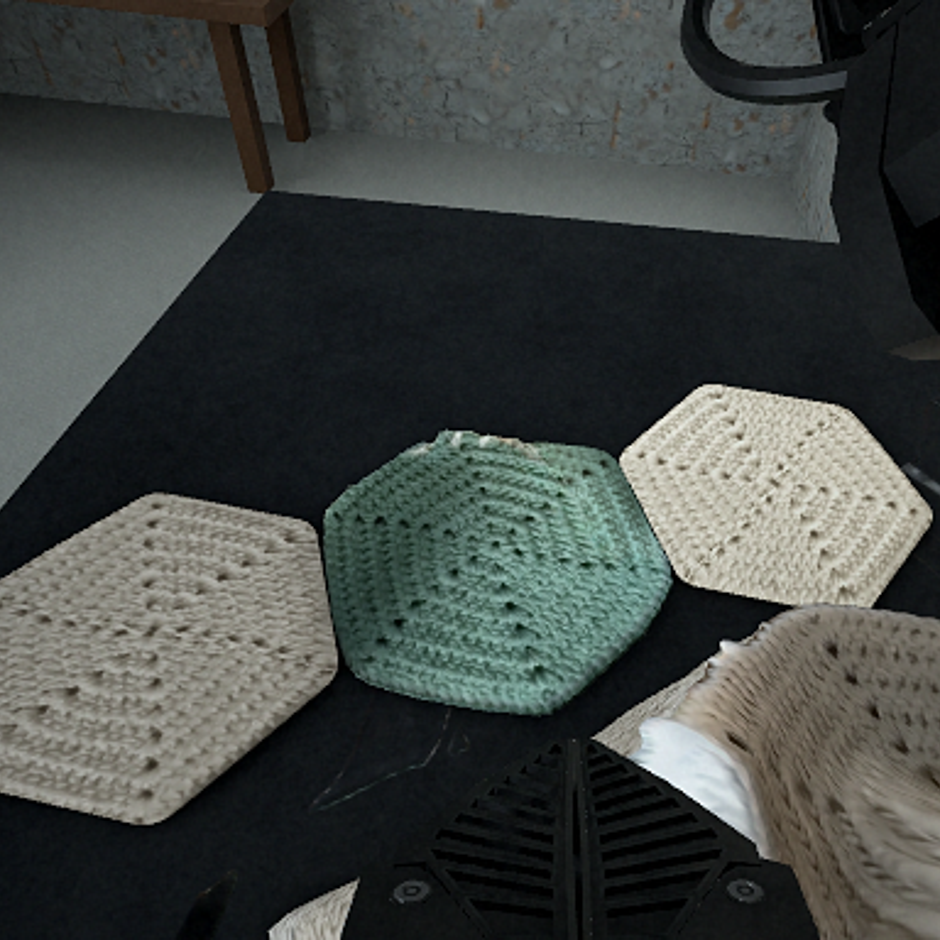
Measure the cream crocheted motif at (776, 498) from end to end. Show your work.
Actual size ≈ 16.5 cm
Opposite edges: (624, 470), (929, 526)
Apparent size = √((929 - 624)² + (526 - 470)²) = 310 px
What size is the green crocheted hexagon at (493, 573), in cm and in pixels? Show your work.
Actual size ≈ 16.9 cm
Opposite edges: (323, 550), (667, 597)
Apparent size = √((667 - 323)² + (597 - 550)²) = 347 px
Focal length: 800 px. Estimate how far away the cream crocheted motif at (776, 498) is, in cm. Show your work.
Depth = focal length · actual size / apparent size = 800 · 16.5 / 310 = 42.6 cm
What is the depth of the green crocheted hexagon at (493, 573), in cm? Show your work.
Depth = focal length · actual size / apparent size = 800 · 16.9 / 347 = 39.0 cm
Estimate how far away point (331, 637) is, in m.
0.363
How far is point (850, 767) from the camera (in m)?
0.228
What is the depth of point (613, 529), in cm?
41.0
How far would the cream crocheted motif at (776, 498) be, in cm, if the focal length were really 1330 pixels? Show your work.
Depth = focal length · actual size / apparent size = 1330 · 16.5 / 310 = 70.8 cm
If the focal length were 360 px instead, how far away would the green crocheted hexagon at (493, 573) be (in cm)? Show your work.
Depth = focal length · actual size / apparent size = 360 · 16.9 / 347 = 17.5 cm
